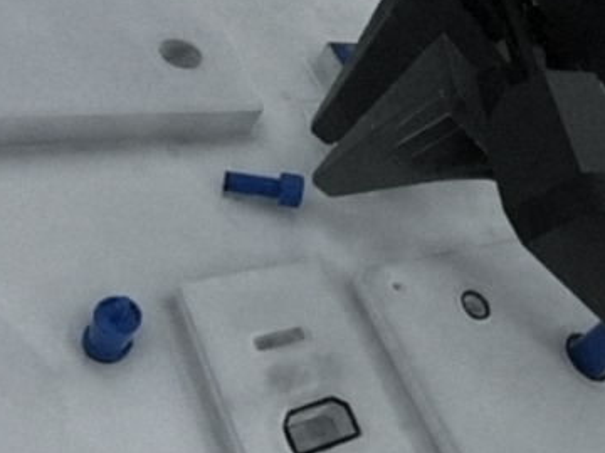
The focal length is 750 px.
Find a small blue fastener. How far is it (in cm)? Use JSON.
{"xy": [291, 197], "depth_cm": 27.0}
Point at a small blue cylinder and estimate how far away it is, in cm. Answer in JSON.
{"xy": [123, 314], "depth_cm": 20.1}
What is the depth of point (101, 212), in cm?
24.1
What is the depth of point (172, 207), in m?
0.255
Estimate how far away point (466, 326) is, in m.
0.268
